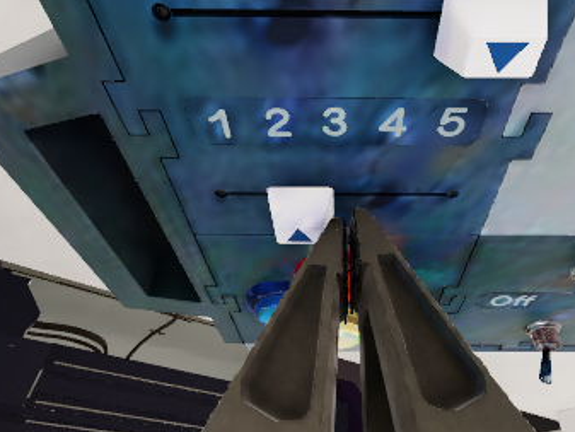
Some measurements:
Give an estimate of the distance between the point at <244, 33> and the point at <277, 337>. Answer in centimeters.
6.4 cm
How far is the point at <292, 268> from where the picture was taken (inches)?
6.3 in
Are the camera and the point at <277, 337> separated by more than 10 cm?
no
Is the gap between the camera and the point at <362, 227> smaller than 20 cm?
yes
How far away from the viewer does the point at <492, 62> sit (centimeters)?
6.2 cm
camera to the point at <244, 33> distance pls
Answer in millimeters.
80 mm
